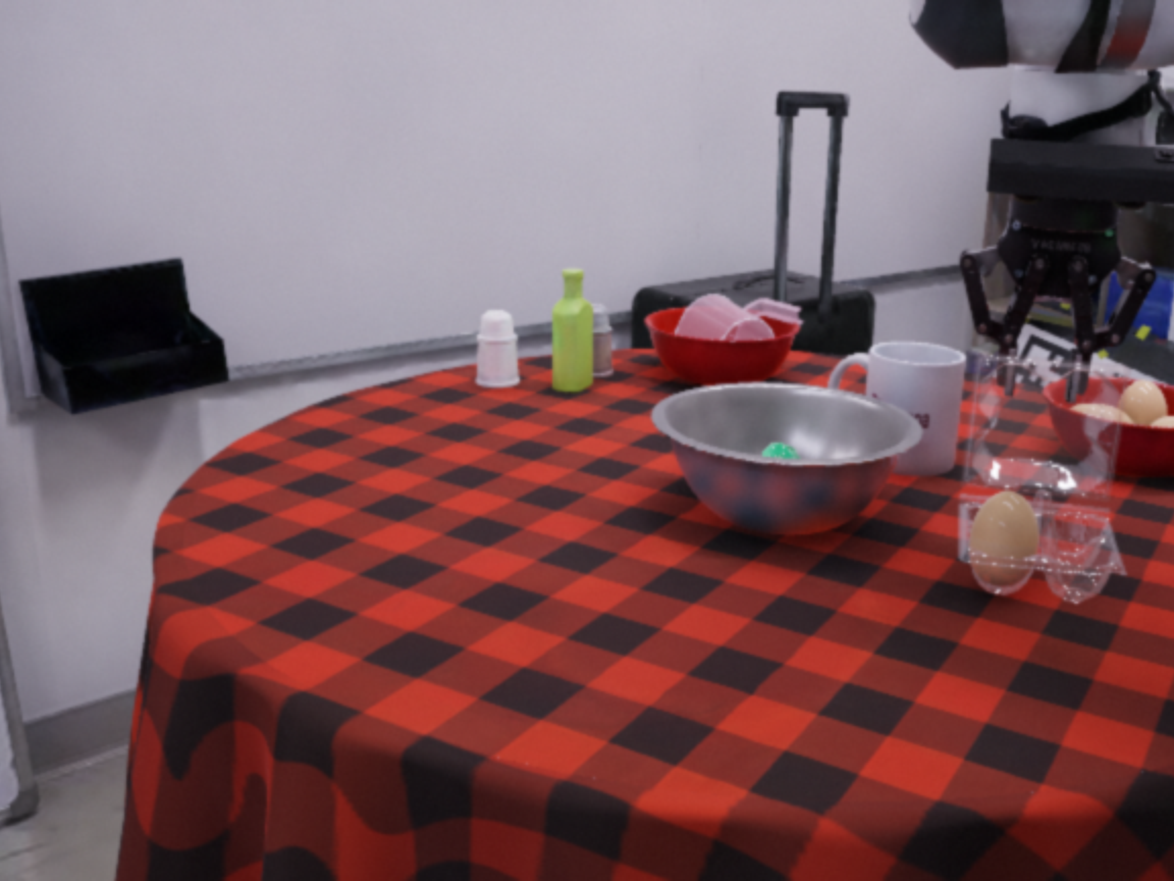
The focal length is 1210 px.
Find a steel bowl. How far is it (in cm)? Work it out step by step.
Position in the image: (832, 492)
Edges: (677, 458), (898, 458)
Span in pixels = 898 - 677 = 221 px
True span ≈ 15.7 cm
Depth = focal length * true span / span in pixels = 1210 * 15.7 / 221 = 86.0 cm
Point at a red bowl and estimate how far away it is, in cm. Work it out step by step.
Position in the image: (732, 364)
Edges: (652, 342), (786, 355)
Span in pixels = sqrt((786 - 652)^2 + (355 - 342)^2) = 135 px
True span ≈ 13.9 cm
Depth = focal length * true span / span in pixels = 1210 * 13.9 / 135 = 124.6 cm
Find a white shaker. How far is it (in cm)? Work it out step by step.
Position in the image: (492, 361)
Edges: (498, 309), (498, 386)
Span in pixels = 386 - 309 = 77 px
True span ≈ 7.6 cm
Depth = focal length * true span / span in pixels = 1210 * 7.6 / 77 = 119.4 cm
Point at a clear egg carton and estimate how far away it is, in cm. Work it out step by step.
Position in the image: (1016, 427)
Edges: (962, 473), (1112, 482)
Span in pixels = sqrt((1112 - 962)^2 + (482 - 473)^2) = 150 px
True span ≈ 10.5 cm
Depth = focal length * true span / span in pixels = 1210 * 10.5 / 150 = 84.7 cm
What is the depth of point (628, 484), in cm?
96.3
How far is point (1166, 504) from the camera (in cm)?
98.6
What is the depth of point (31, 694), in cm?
173.9
